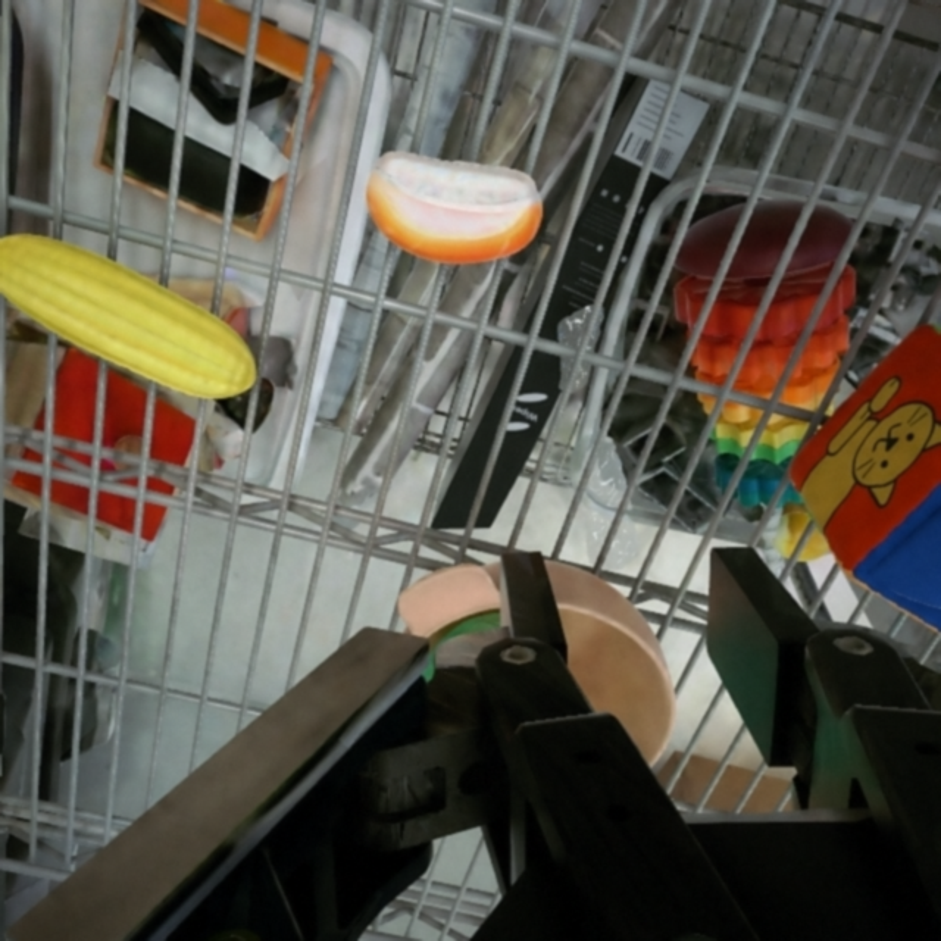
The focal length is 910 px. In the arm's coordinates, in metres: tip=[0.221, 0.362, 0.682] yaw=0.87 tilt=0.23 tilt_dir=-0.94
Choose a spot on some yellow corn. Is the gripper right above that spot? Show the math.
Yellow corn: pixel (121, 335)
Going straight down, the gripper lands at: (529, 83)
Gap right in the image ≈ -0.157 m
Gap up in the image ≈ -0.011 m
Image right, in the arm's axes = (cos(yaw), sin(yaw)) = (cos(0.87), sin(0.87)) = (0.645, 0.764)
Image up, in the arm's axes = (-sin(yaw), cos(yaw)) = (-0.764, 0.645)
Move = gap right × image right + gap up × image up = -0.157 × (0.645, 0.764) + (-0.011) × (-0.764, 0.645) = (-0.093, -0.127) m
Target = tip + move = (0.221, 0.362) + (-0.093, -0.127) = (0.128, 0.235) m
Distance to move = √((-0.093)² + (-0.127)²) = 0.157 m
Lined up (within 0.02 m)? 0.157 ≥ 0.02, so no
